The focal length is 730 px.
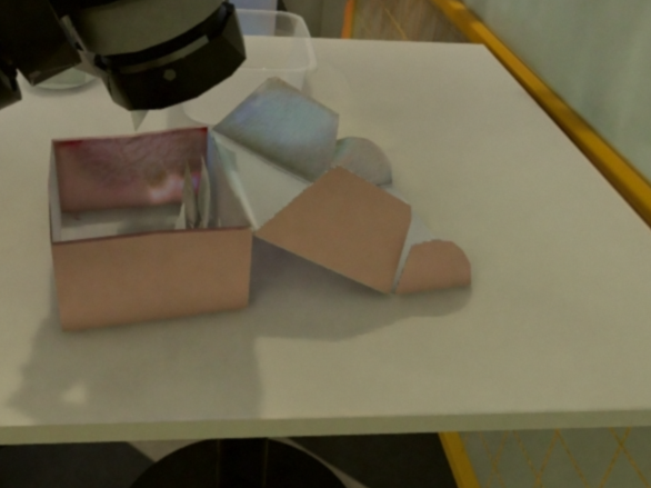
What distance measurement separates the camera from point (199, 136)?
68.3cm

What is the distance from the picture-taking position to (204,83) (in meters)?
0.312

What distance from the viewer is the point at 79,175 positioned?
0.665 m

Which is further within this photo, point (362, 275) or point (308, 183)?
point (308, 183)

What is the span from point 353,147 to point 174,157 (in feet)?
0.610

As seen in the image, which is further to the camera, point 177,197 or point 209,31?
point 177,197

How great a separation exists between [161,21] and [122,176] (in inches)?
16.21

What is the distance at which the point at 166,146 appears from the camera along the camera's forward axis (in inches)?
26.70

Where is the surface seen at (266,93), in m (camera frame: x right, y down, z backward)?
(-0.057, -0.143, -0.690)

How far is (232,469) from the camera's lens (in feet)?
3.551

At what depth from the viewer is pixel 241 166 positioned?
65.9cm

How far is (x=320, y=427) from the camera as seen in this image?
1.681ft

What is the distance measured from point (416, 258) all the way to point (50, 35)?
0.387m

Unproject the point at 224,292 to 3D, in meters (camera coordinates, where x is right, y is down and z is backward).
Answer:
(-0.080, 0.039, -0.578)

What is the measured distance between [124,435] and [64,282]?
119mm

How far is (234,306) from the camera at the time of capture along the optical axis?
59.0 cm
